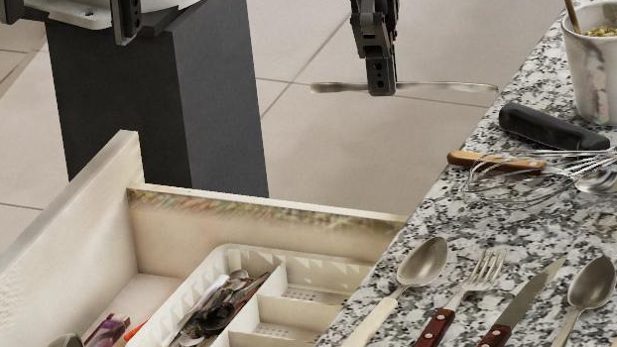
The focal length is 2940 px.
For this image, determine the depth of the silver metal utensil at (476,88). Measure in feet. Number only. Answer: 7.8
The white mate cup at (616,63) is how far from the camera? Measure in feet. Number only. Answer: 8.0
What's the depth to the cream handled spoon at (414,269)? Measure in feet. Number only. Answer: 7.5
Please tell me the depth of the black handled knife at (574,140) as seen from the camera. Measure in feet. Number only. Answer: 7.9
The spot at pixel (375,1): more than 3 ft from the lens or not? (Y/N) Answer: Y.
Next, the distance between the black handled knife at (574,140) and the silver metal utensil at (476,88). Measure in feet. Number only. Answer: 0.4
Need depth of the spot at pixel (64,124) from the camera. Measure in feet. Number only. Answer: 9.3
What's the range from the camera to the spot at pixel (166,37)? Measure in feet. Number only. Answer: 8.9
